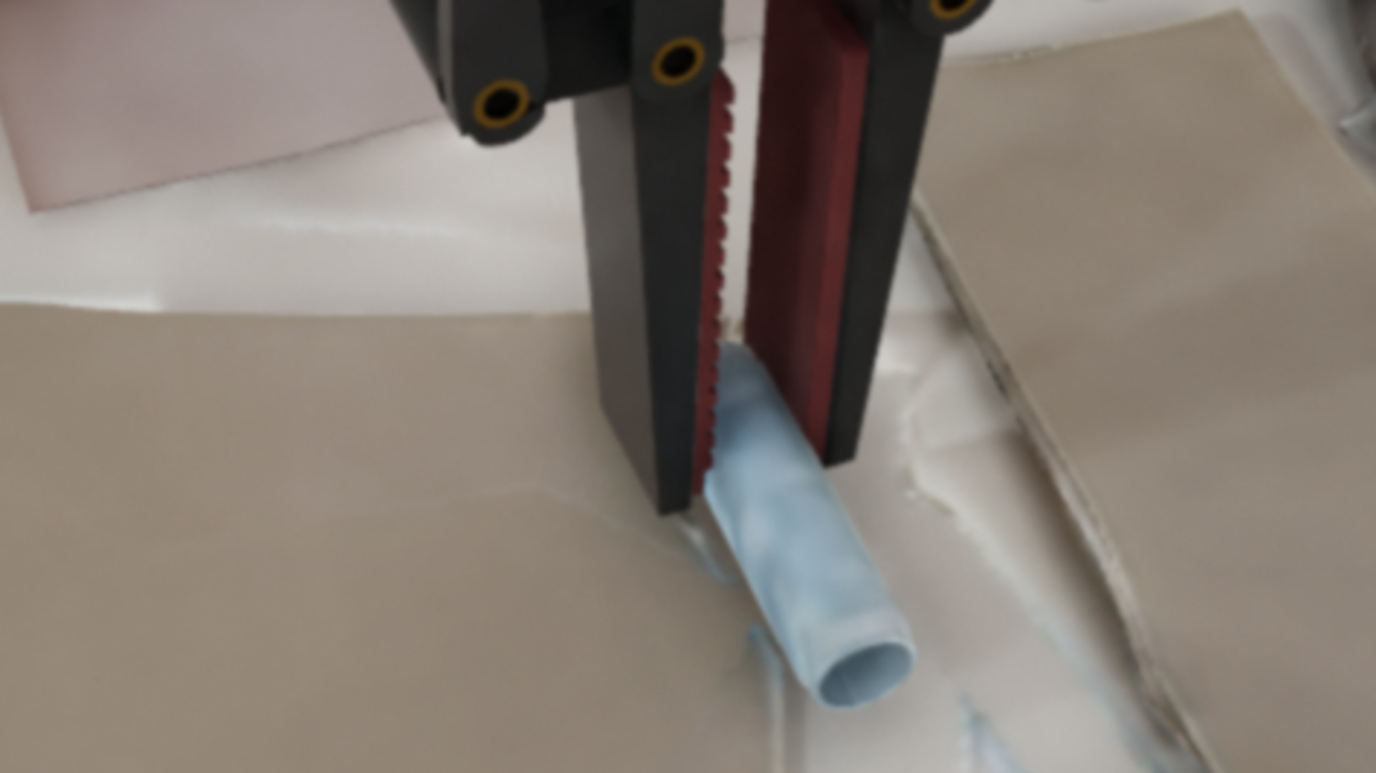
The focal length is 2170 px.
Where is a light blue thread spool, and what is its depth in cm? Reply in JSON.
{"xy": [818, 557], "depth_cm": 27.3}
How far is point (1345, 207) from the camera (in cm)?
35.3
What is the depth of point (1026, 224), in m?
0.351
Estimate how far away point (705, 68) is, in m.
0.229
